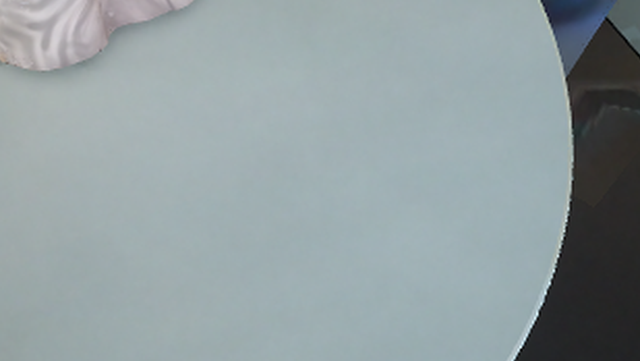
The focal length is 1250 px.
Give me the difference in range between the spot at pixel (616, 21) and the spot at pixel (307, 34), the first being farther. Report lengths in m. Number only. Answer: 1.150
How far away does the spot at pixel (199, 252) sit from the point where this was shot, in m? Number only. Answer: 0.907
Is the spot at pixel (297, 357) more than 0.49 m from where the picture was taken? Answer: Yes
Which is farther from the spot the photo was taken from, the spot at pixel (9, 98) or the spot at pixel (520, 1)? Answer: spot at pixel (520, 1)
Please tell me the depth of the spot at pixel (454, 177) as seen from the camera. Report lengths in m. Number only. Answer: 0.989
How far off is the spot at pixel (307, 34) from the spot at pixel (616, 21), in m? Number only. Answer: 1.274
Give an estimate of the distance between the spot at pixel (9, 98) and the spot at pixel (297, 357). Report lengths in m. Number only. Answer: 0.308
